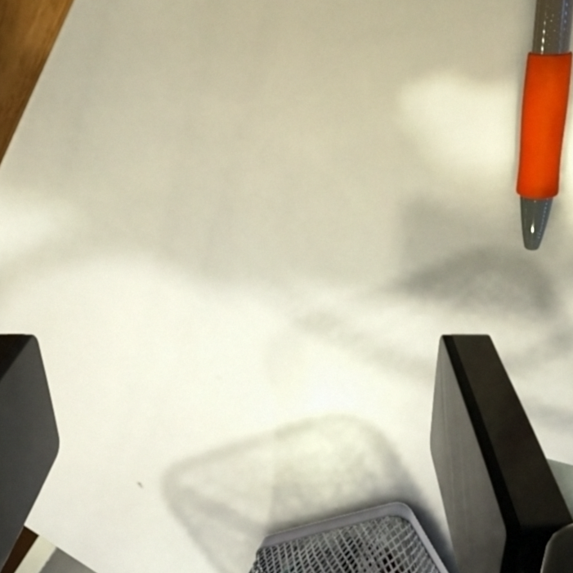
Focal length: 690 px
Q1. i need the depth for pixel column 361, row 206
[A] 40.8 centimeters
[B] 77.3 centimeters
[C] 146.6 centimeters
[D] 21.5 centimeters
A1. D

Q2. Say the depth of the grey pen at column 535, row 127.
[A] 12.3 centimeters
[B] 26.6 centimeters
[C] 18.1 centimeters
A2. C

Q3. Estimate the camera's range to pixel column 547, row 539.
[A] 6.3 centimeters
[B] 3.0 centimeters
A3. A

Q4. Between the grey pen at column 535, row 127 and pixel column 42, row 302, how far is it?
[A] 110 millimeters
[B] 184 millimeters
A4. B

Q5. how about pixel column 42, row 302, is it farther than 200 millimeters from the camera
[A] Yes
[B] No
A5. A

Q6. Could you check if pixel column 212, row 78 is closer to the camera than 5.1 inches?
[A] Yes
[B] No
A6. B

